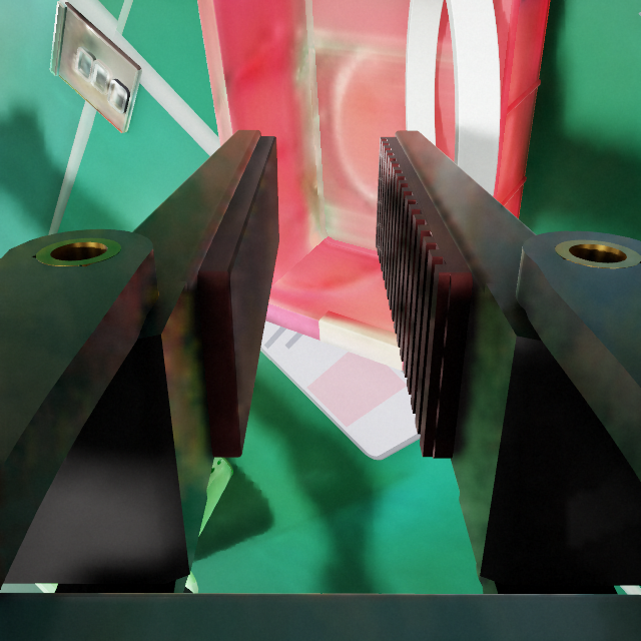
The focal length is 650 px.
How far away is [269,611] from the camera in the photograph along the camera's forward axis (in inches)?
0.99

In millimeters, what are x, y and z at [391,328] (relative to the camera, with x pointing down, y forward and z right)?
(3, 238, 26)

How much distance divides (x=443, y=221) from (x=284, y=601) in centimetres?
5.5

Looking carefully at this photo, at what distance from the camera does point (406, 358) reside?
0.271ft

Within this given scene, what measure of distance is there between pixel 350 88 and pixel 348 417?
0.555 ft

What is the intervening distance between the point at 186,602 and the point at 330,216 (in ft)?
0.849

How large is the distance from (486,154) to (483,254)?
94 millimetres

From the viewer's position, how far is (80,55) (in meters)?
0.306

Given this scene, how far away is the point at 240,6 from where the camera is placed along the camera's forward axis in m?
0.202

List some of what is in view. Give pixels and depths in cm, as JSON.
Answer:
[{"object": "small square plate", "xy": [85, 62], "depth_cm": 30.8}]

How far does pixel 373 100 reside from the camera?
23.6 centimetres

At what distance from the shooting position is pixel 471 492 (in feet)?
0.196

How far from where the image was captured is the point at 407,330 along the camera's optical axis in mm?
82

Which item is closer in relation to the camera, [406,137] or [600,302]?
[600,302]

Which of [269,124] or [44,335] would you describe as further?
[269,124]

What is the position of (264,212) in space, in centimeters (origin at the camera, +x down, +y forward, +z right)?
(-1.6, 9.6, -0.8)

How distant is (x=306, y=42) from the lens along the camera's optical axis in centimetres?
23.7

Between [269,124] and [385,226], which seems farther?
[269,124]
